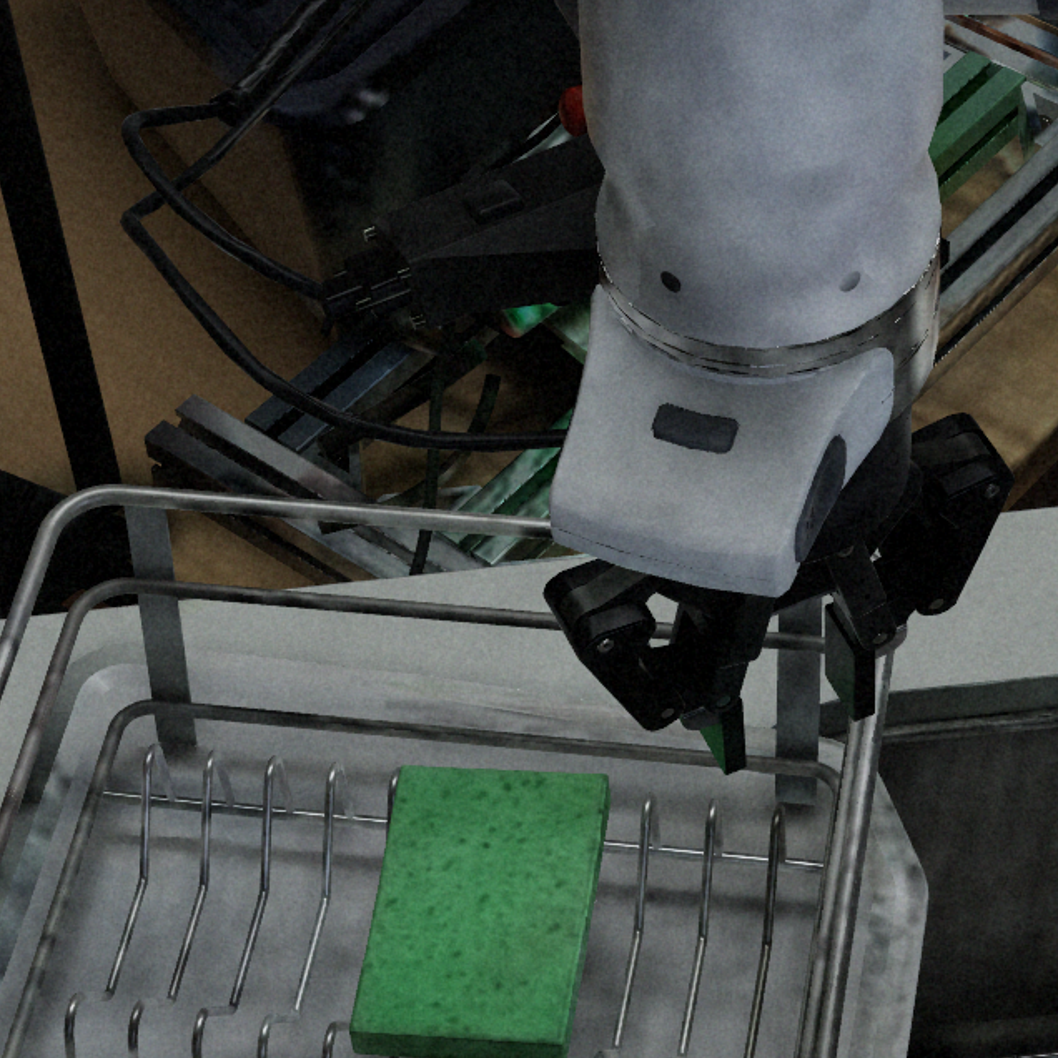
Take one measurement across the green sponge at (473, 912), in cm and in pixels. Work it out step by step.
Actual size ≈ 7.7 cm
Opposite edges: (376, 895), (588, 932)
Size in the image = √((588 − 376)² + (932 − 895)²) = 215 px
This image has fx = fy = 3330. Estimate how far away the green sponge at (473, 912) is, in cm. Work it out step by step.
Depth = focal length × actual size / size in the image = 3330 × 7.7 / 215 = 119.3 cm
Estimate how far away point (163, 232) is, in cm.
181.8
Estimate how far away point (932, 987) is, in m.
1.44
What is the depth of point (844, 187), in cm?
78.3
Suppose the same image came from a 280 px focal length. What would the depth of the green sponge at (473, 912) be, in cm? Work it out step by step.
Depth = focal length × actual size / size in the image = 280 × 7.7 / 215 = 10.0 cm
